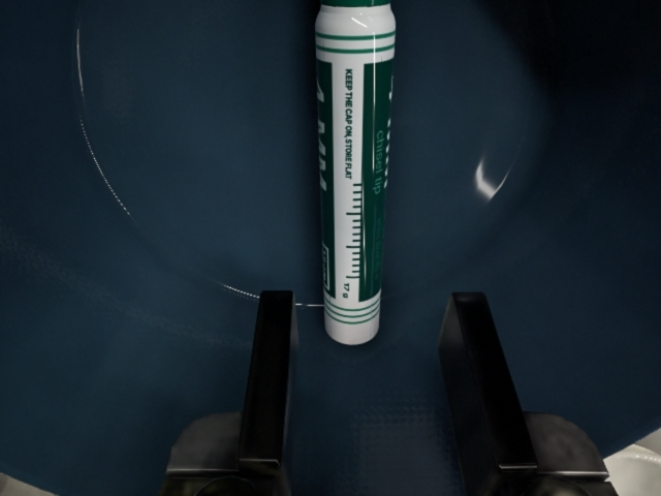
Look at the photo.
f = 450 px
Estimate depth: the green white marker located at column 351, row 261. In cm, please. About 12.2 centimeters.
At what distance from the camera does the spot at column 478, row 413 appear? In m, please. About 0.080 meters.
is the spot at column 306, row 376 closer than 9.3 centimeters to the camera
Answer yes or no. No.
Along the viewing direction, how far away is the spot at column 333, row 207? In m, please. About 0.115 meters.
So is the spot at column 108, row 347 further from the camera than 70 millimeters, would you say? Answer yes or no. Yes.
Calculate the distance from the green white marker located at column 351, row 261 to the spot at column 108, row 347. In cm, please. About 6.7 centimeters.
